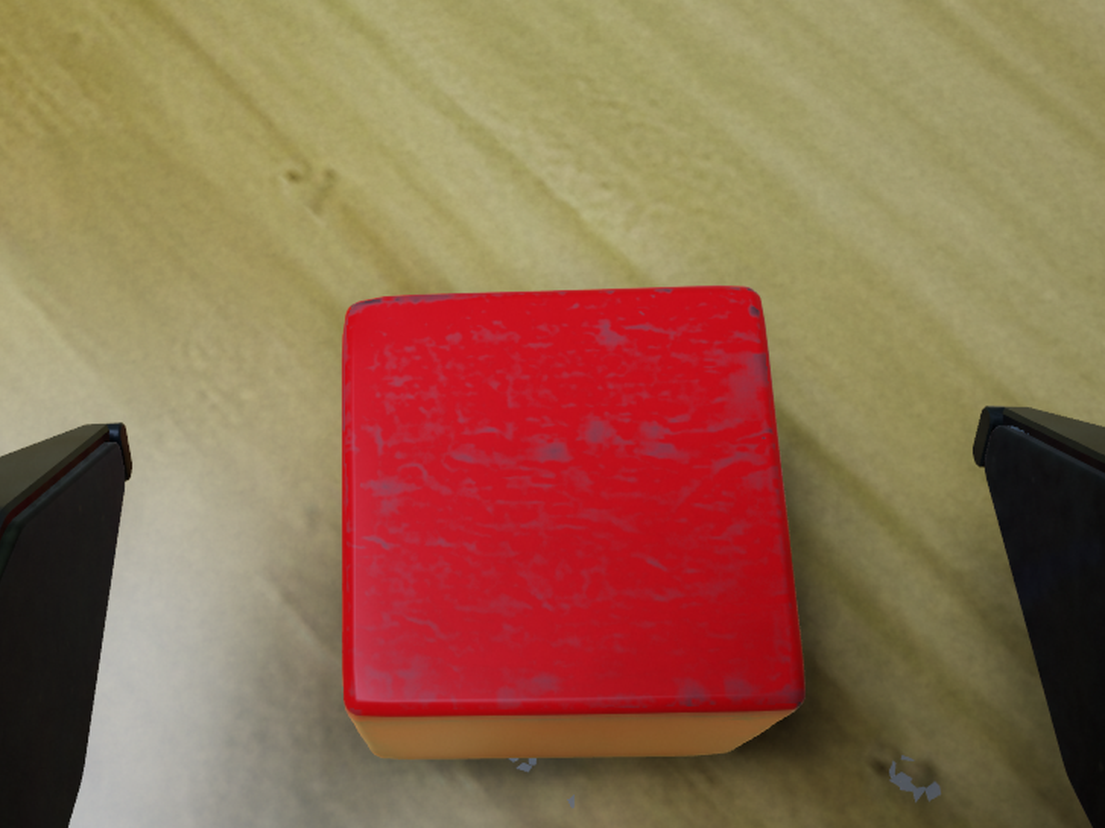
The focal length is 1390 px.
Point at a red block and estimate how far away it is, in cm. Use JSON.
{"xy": [493, 568], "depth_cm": 12.3}
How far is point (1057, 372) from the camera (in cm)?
16.7
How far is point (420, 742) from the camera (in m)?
0.139
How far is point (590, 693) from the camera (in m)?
0.119
